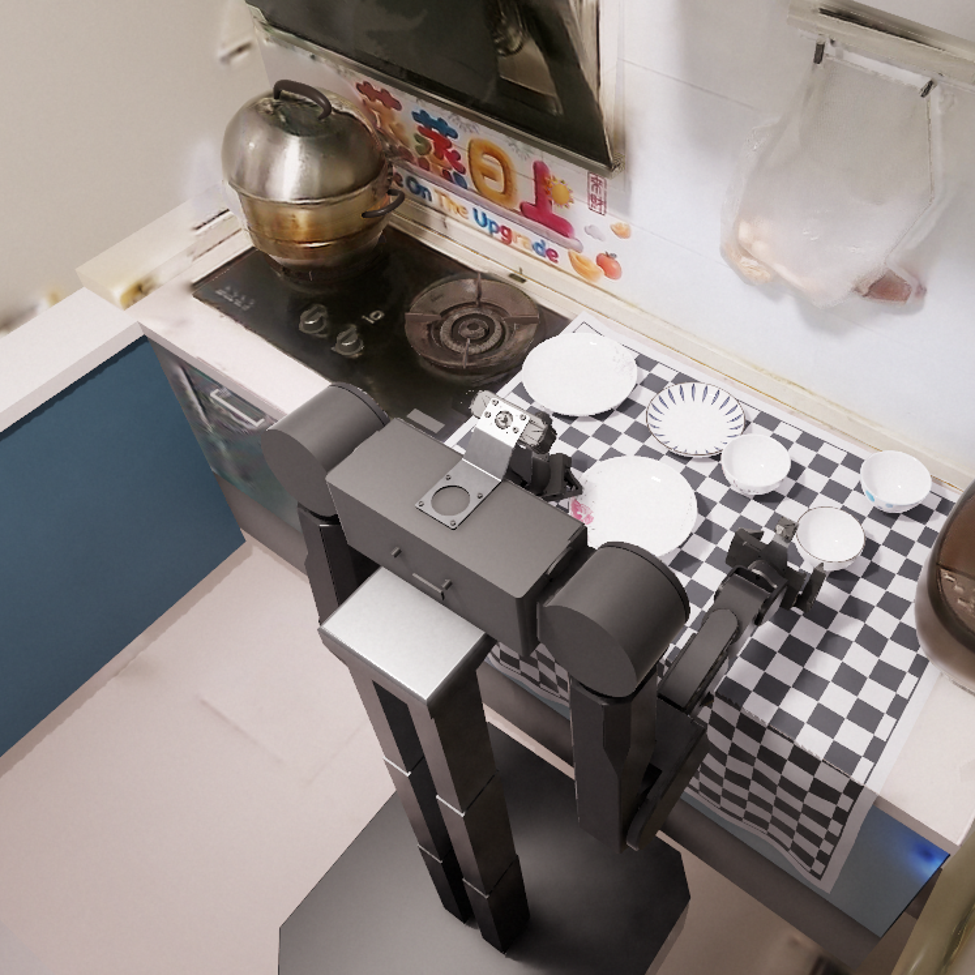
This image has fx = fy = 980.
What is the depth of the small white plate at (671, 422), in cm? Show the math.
True span ≈ 17.8 cm
Edges: (646, 419), (744, 419)
Span in the image = 744 - 646 = 98 px
Distance from the camera = focal length * true span / span in the image = 980 * 17.8 / 98 = 178.0 cm
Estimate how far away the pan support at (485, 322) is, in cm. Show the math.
True span ≈ 25.3 cm
Edges: (414, 347), (535, 305)
Span in the image = sqrt((535 - 414)^2 + (347 - 305)^2) = 128 px
Distance from the camera = focal length * true span / span in the image = 980 * 25.3 / 128 = 193.7 cm
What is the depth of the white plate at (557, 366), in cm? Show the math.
True span ≈ 21.4 cm
Edges: (522, 374), (636, 374)
Span in the image = 636 - 522 = 114 px
Distance from the camera = focal length * true span / span in the image = 980 * 21.4 / 114 = 184.0 cm
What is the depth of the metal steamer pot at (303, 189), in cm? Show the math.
True span ≈ 31.2 cm
Edges: (237, 220), (377, 135)
Span in the image = sqrt((377 - 237)^2 + (220 - 135)^2) = 164 px
Distance from the camera = focal length * true span / span in the image = 980 * 31.2 / 164 = 186.4 cm
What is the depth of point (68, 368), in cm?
186.5
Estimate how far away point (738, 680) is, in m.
1.452
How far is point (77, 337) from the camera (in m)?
1.916
